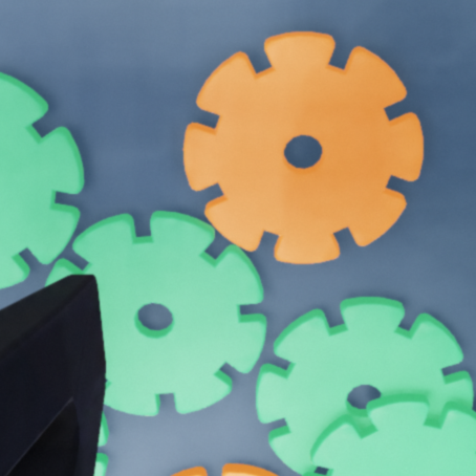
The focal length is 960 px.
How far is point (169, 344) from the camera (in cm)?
14.1
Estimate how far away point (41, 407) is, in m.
0.080
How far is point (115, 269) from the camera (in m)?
0.137
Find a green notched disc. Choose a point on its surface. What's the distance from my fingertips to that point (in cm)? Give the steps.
Where the fingertips would meet: at (293, 312), depth: about 10.5 cm
Green notched disc: at (337, 350), depth: about 14.2 cm
Ahead = object depth - fingertip depth = 14.2 - 10.5 = 3.7 cm
Right of the fingertips: about 0.7 cm
Down from the fingertips: about 1.0 cm
Straight-line distance = sqrt(ahead^2 + right^2 + down^2) = sqrt(3.7^2 + 0.7^2 + 1.0^2) = 3.9 cm
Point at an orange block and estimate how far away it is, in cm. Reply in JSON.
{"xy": [287, 91], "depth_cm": 12.8}
